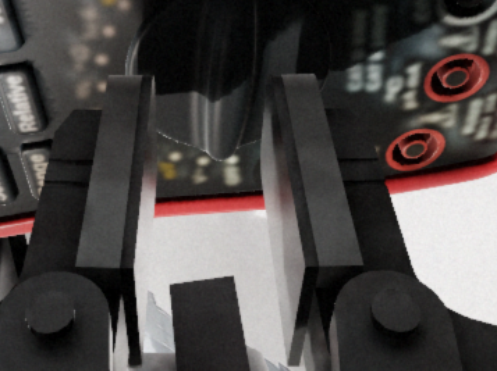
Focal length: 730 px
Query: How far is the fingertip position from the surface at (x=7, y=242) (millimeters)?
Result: 120mm.
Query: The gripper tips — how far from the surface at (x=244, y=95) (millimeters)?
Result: 16mm.
